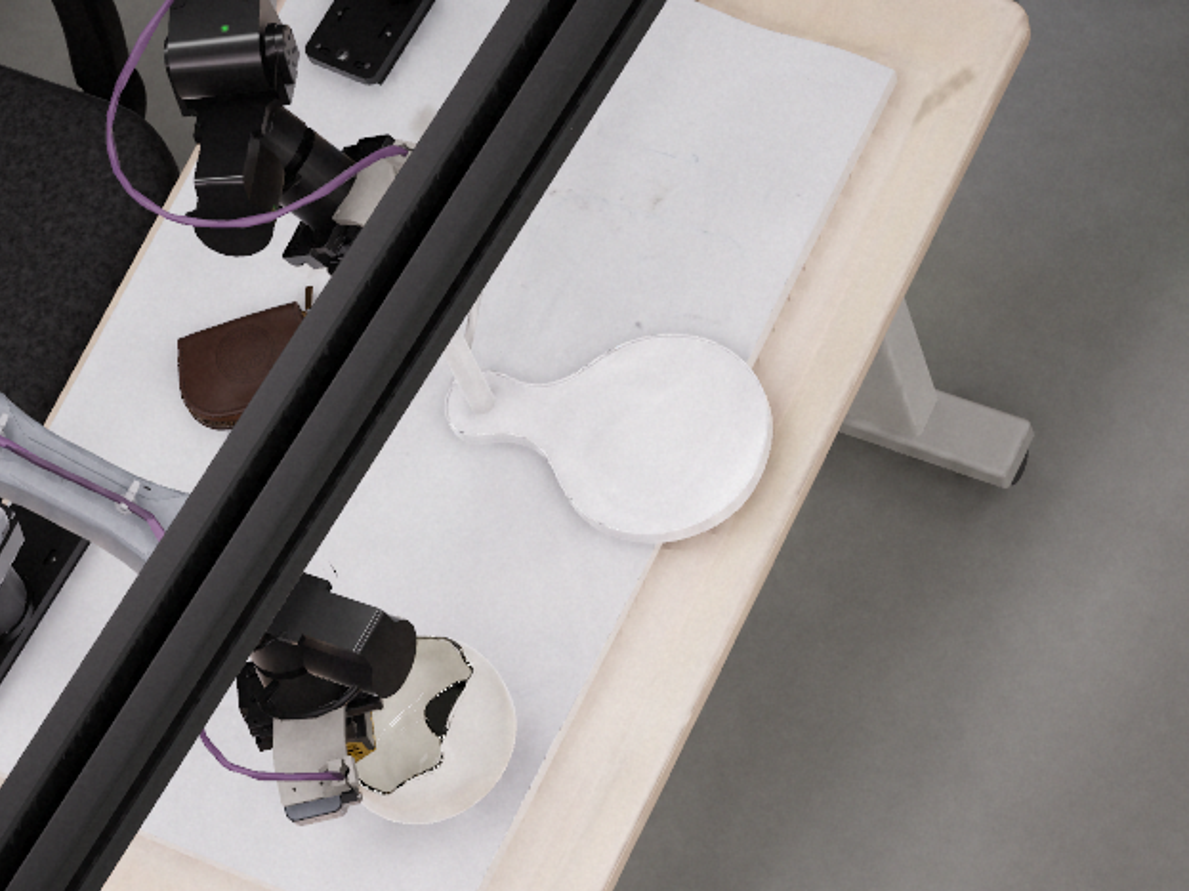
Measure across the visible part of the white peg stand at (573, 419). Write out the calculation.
Actual size: about 26.0 cm
Opposite edges: (446, 394), (767, 459)
Size in pixels = sqrt((767 - 446)^2 + (459 - 394)^2) = 328 px
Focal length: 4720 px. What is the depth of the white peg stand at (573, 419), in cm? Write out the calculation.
Distance from the camera = focal length * actual size / size in pixels = 4720 * 26.0 / 328 = 374.1 cm
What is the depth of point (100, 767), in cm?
174.2
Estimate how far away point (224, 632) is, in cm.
176.5
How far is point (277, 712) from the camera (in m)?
3.275
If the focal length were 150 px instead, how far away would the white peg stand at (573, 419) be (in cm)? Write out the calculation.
Distance from the camera = focal length * actual size / size in pixels = 150 * 26.0 / 328 = 11.9 cm
